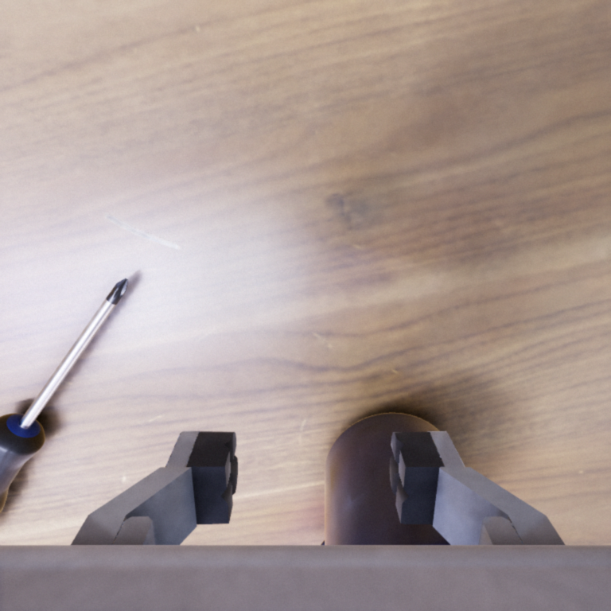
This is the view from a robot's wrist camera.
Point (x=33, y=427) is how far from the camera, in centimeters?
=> 24.9cm
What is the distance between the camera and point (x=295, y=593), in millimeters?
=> 69mm
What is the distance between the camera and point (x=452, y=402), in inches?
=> 10.2in
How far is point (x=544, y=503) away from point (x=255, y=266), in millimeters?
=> 227mm
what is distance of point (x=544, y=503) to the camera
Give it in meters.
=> 0.281m
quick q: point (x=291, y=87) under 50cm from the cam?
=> yes
